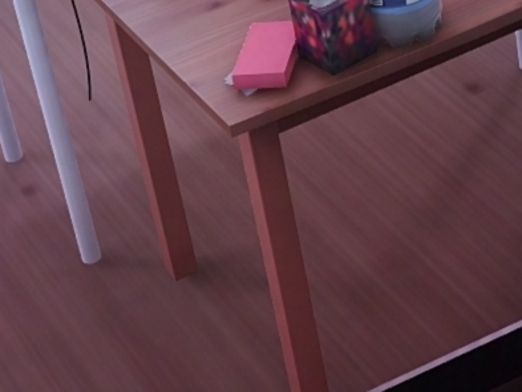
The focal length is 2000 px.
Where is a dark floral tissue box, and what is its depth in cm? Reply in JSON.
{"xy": [322, 33], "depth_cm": 315.8}
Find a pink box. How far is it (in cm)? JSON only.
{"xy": [270, 60], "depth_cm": 319.9}
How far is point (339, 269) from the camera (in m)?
3.959
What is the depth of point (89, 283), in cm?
404.8
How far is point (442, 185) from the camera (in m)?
4.140
